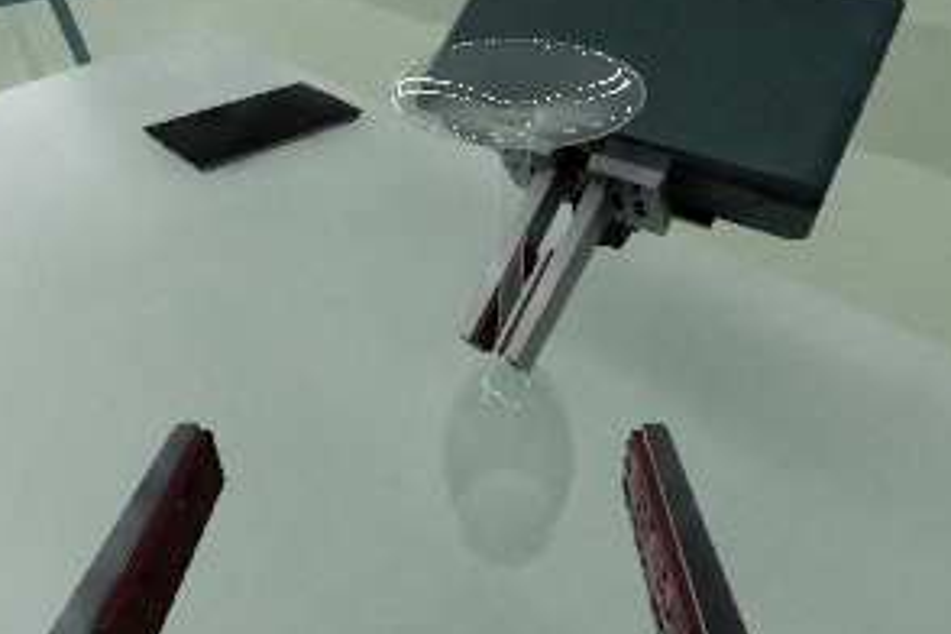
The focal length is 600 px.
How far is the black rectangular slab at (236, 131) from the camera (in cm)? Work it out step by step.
Real size ≈ 20.2 cm
Edge pixels: (168, 151), (344, 100)
Apparent size = √((344 - 168)² + (151 - 100)²) = 183 px
Depth = focal length × real size / apparent size = 600 × 20.2 / 183 = 66.2 cm
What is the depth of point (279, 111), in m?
0.705
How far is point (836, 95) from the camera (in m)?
0.180
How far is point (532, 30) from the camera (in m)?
0.229
